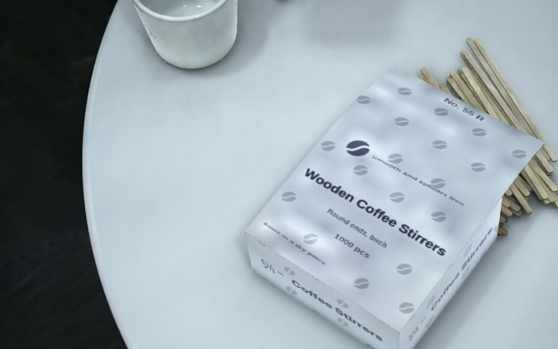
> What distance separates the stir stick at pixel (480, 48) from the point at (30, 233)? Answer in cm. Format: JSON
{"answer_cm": 98.0}
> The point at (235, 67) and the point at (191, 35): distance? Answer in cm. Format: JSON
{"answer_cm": 7.1}
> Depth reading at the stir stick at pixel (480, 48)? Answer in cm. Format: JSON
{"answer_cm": 114.0}
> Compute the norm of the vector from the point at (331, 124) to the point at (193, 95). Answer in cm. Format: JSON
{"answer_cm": 12.6}
